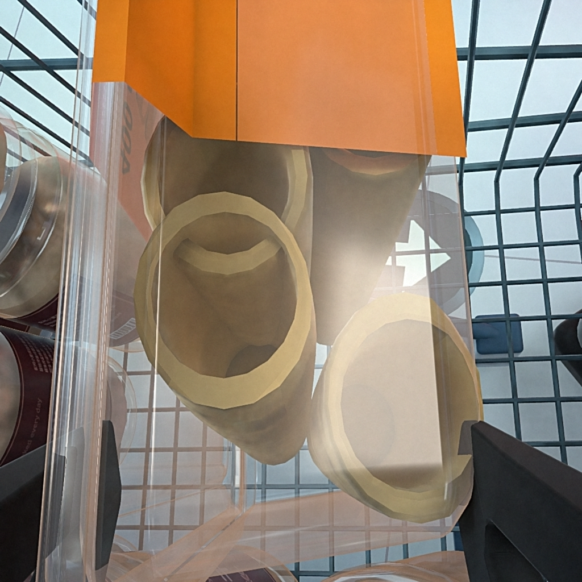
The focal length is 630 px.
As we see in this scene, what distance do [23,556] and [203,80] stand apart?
66 mm

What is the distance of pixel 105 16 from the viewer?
79 millimetres

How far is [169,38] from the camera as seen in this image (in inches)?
3.43

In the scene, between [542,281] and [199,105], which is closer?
[199,105]

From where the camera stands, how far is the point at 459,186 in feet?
1.393

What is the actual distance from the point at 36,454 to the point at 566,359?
0.367m

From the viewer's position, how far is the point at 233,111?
91 millimetres

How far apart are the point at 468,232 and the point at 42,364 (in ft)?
2.180

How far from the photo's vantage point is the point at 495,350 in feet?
2.275

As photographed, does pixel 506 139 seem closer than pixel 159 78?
No

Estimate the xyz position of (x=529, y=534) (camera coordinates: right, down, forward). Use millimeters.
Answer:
(25, 26, 67)

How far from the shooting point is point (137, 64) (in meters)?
0.079

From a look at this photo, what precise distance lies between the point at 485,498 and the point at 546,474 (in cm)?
1.6

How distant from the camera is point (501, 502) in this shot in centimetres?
7.5

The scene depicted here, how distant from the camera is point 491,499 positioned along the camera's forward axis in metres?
0.078

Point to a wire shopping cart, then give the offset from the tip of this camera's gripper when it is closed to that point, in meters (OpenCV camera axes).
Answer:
[489, 332], offset (0.219, 0.021, 0.602)

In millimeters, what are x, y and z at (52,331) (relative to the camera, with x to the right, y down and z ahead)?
(-159, 27, 419)

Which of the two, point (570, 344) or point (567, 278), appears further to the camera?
point (570, 344)
